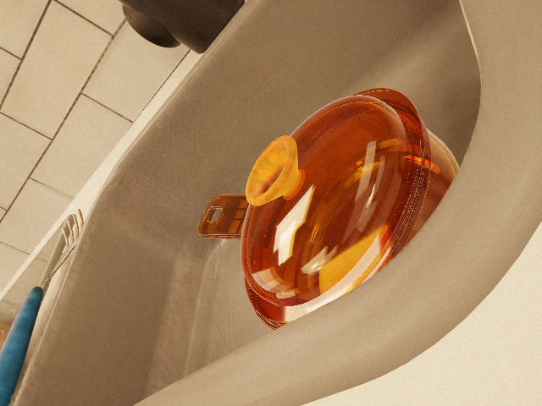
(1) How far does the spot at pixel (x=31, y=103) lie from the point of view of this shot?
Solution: That's 13.4 inches.
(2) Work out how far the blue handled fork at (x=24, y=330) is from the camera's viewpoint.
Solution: Roughly 10.4 inches.
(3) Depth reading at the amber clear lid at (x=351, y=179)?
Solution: Close to 5.9 inches.
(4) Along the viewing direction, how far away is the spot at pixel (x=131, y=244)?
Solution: That's 11.7 inches.
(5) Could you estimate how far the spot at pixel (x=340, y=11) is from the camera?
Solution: 8.3 inches or so.
